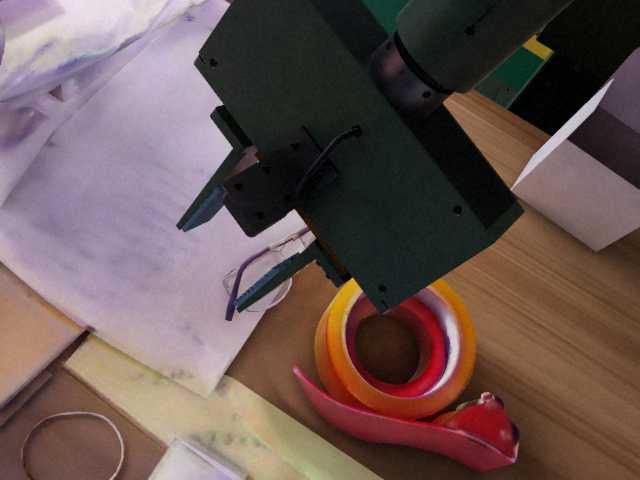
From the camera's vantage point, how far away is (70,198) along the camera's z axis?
497 mm

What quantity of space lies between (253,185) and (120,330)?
240mm

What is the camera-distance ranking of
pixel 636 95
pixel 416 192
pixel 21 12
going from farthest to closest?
pixel 636 95 > pixel 21 12 > pixel 416 192

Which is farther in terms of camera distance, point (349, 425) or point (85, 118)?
point (85, 118)

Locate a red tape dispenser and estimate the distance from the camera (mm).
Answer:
(372, 402), 434 mm

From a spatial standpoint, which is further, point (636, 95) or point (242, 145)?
point (636, 95)

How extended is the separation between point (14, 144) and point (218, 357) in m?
0.222

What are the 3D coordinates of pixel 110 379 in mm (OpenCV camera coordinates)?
(-153, 102, 460)

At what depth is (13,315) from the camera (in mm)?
461

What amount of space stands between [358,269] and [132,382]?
0.246 metres

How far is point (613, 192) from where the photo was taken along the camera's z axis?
503 mm

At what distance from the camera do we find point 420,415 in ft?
1.433

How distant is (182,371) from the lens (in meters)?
0.468

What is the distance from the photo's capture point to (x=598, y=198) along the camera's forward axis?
20.39 inches

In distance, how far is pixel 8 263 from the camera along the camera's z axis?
0.468 m

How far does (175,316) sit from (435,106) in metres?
0.292

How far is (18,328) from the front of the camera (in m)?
0.458

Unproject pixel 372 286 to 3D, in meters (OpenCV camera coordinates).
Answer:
(0.024, 0.022, 0.293)
